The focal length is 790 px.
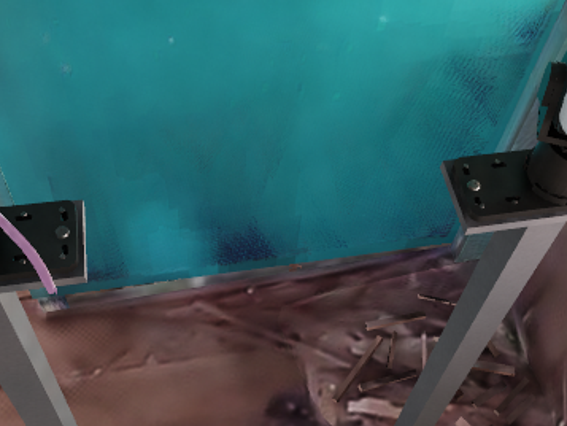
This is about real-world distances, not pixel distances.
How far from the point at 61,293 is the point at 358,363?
63.0 centimetres

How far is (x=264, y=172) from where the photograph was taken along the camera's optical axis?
1.430 m

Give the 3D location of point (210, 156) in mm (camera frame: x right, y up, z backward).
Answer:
(-126, 98, -1354)

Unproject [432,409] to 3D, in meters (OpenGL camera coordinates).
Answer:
(0.238, -0.311, -1.266)

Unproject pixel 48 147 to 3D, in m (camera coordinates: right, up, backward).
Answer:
(-0.370, 0.105, -1.243)

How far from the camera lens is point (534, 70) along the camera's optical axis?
133.2 cm

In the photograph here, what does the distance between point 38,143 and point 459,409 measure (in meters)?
0.963

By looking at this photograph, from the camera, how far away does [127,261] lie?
159.6 cm

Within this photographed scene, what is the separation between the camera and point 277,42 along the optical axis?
114.8 centimetres

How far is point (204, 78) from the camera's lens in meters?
1.183

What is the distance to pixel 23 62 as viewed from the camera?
1.079 meters

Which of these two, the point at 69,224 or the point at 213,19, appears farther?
the point at 213,19

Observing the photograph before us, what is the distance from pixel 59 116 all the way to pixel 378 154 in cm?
58.5

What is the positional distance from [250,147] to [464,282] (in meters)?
0.697

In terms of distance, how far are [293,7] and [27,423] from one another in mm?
650

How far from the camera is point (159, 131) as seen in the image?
1267 mm

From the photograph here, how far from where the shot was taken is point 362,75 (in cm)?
125.4

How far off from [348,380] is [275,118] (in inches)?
23.95

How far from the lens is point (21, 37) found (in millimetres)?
1040
